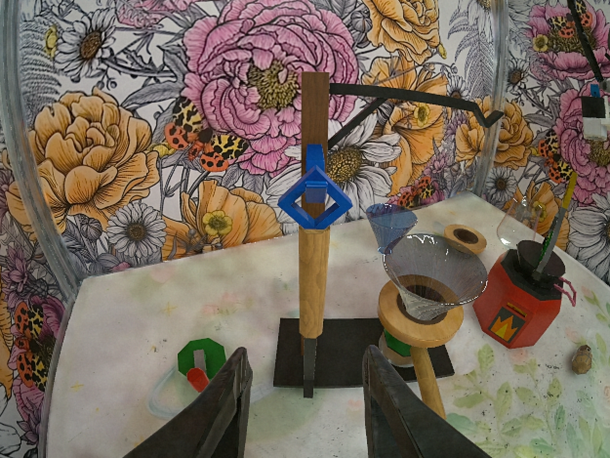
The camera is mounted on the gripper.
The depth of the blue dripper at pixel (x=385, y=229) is 433 mm.
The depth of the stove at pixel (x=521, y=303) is 261 mm.
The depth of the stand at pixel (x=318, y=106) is 160 mm.
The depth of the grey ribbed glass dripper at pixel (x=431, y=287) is 276 mm.
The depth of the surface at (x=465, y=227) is 528 mm.
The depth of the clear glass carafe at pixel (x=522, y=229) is 461 mm.
